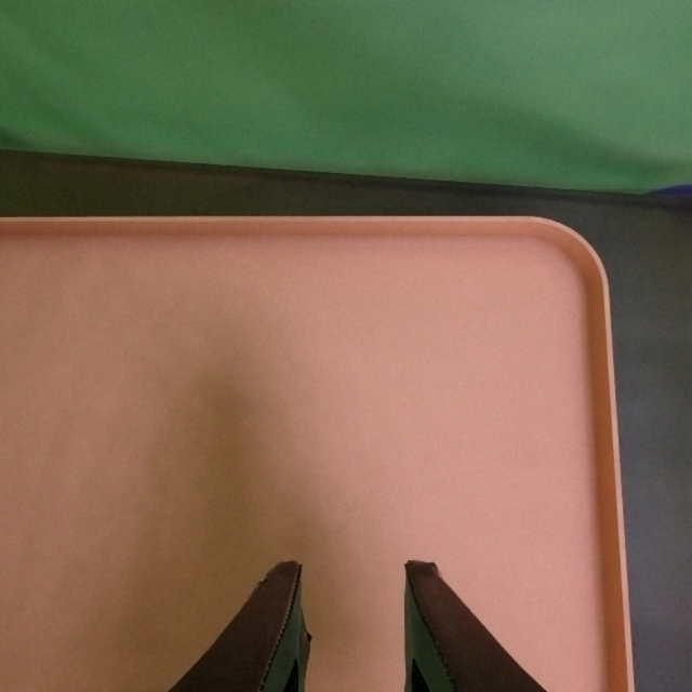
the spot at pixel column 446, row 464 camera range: 19.9 cm.
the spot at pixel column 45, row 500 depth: 21.1 cm.
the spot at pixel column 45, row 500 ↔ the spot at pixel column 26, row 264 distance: 11.2 cm.
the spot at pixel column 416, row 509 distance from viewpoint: 19.7 cm.
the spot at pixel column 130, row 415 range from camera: 21.5 cm.
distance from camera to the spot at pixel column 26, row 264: 23.5 cm.
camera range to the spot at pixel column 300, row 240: 22.4 cm.
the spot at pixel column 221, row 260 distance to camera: 22.6 cm.
